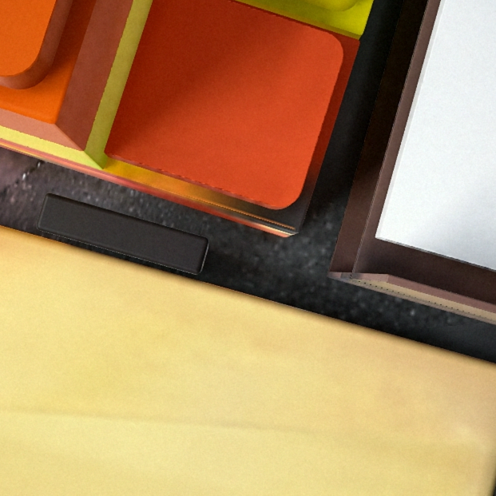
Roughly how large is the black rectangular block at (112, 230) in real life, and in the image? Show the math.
Actual size ≈ 6.5 cm
Opposite edges: (40, 210), (205, 257)
Size in the image = sqrt((205 - 40)^2 + (257 - 210)^2) = 172 px
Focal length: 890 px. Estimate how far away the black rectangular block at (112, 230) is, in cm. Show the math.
Depth = focal length * actual size / size in the image = 890 * 6.5 / 172 = 33.6 cm
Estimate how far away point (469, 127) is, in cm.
37.9
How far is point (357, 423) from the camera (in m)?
0.415
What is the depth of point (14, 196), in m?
0.466
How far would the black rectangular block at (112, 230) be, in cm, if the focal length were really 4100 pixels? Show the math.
Depth = focal length * actual size / size in the image = 4100 * 6.5 / 172 = 154.9 cm
